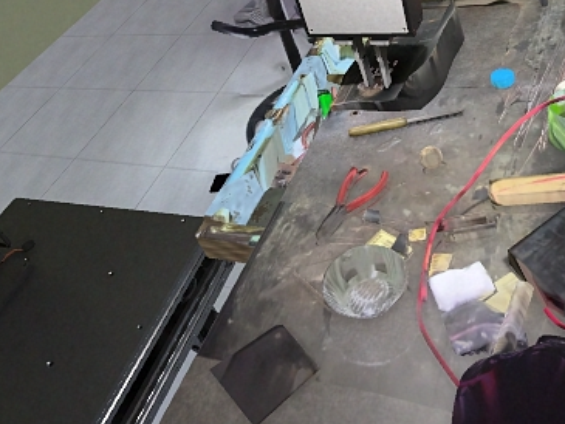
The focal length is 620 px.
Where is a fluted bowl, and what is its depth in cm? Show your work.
Position in the image: (380, 279)
Endpoints: (321, 280), (408, 280)
Apparent size = 408 - 321 = 87 px
True size ≈ 8.9 cm
Depth = focal length * true size / apparent size = 620 * 8.9 / 87 = 63.4 cm
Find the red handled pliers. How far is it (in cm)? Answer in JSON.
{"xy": [333, 215], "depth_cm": 73.4}
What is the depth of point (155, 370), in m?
1.106
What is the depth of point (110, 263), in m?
1.186
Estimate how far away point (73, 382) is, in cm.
100.4
